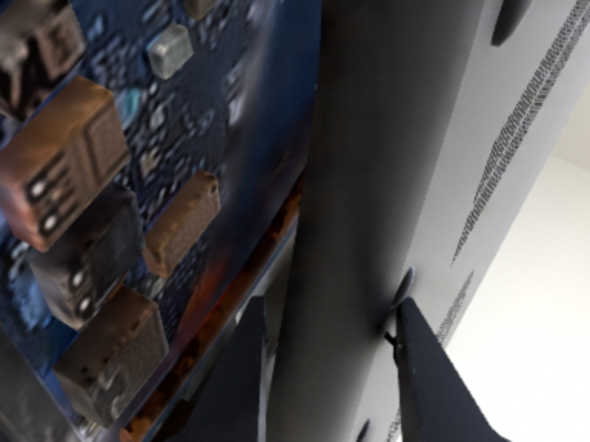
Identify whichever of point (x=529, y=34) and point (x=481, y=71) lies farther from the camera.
point (x=529, y=34)

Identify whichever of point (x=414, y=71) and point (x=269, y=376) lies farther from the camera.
point (x=269, y=376)

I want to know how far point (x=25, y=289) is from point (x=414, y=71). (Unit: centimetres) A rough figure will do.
around 6 cm

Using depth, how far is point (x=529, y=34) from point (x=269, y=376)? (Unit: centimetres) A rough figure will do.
around 12 cm

